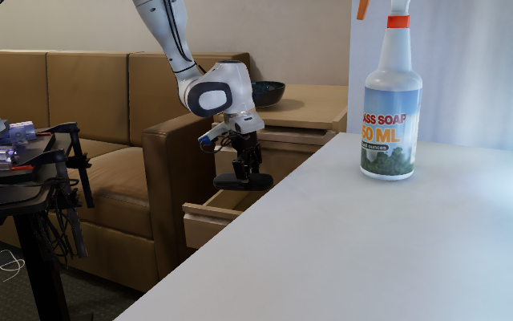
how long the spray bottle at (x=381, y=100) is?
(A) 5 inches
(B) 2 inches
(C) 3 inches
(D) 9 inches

(D) 9 inches

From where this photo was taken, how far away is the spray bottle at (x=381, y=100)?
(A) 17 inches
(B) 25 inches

(B) 25 inches

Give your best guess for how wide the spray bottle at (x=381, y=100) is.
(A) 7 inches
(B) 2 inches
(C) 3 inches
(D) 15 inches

(C) 3 inches

